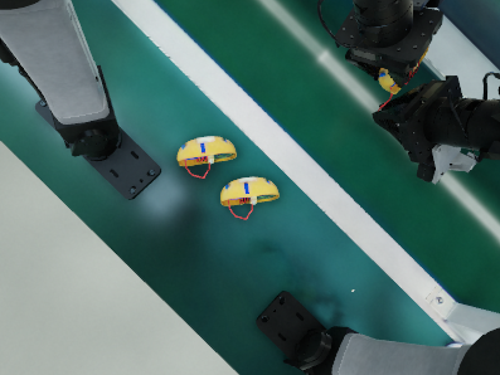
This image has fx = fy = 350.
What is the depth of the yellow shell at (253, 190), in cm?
52.8
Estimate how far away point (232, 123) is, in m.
0.559
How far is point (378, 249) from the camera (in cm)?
56.3
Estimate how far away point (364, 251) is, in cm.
56.1
